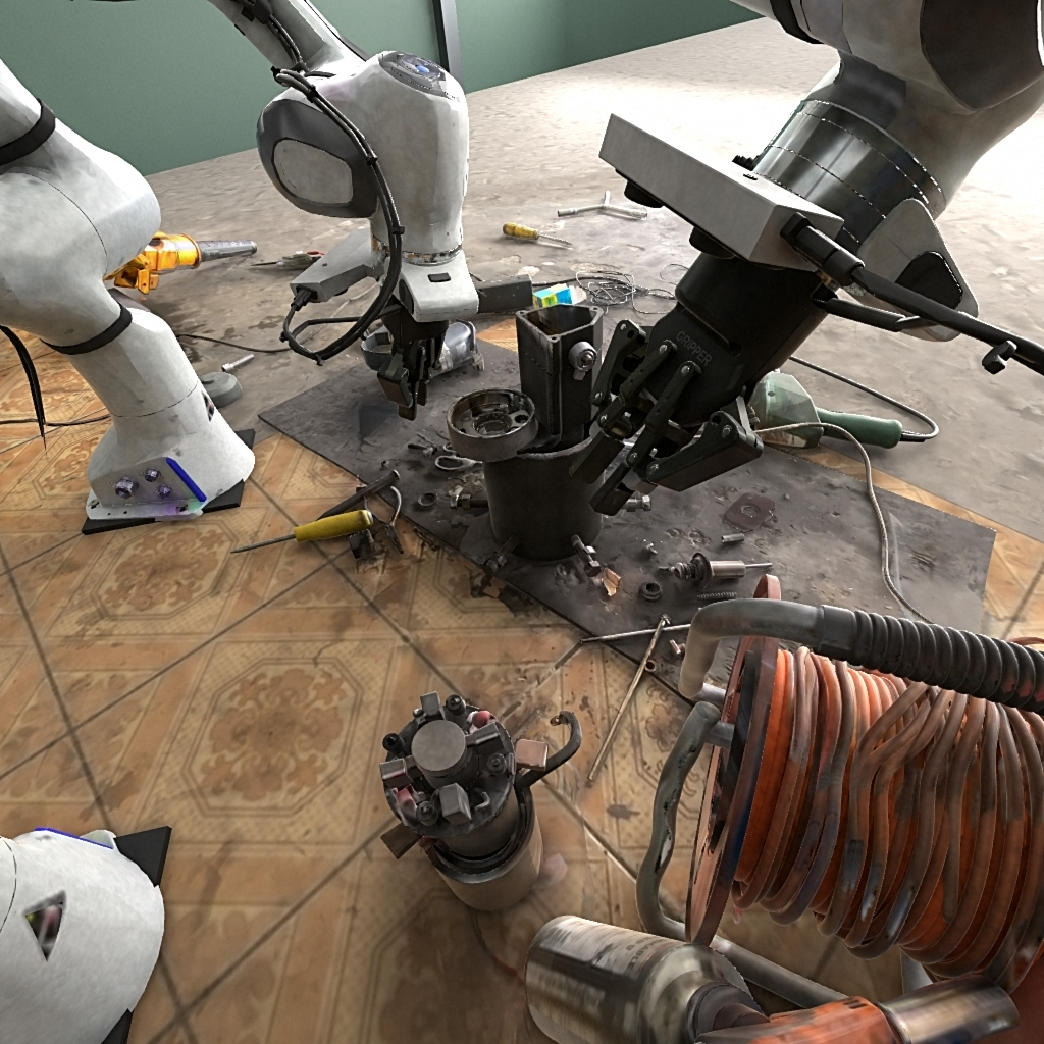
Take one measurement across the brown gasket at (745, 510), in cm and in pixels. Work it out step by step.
Actual span ≈ 4.6 cm
Edge pixels: (732, 503), (767, 521)
Span in pixels = √((767 - 732)² + (521 - 503)²) = 39 px
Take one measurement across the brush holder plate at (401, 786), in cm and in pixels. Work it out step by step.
Actual span ≈ 7.8 cm
Edge pixels: (400, 821), (493, 715)
Span in pixels = √((493 - 400)² + (821 - 715)²) = 141 px
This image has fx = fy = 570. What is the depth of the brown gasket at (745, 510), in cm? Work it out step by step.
Distance = focal length · actual span / span in pixels = 570 · 4.6 / 39 = 67.2 cm
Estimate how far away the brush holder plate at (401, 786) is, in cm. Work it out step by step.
Distance = focal length · actual span / span in pixels = 570 · 7.8 / 141 = 31.5 cm
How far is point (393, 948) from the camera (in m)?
0.43
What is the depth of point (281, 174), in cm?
48.8
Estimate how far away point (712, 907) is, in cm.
27.5
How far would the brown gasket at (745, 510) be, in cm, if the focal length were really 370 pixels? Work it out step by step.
Distance = focal length · actual span / span in pixels = 370 · 4.6 / 39 = 43.6 cm
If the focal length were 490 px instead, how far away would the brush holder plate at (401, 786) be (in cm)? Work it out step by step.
Distance = focal length · actual span / span in pixels = 490 · 7.8 / 141 = 27.1 cm
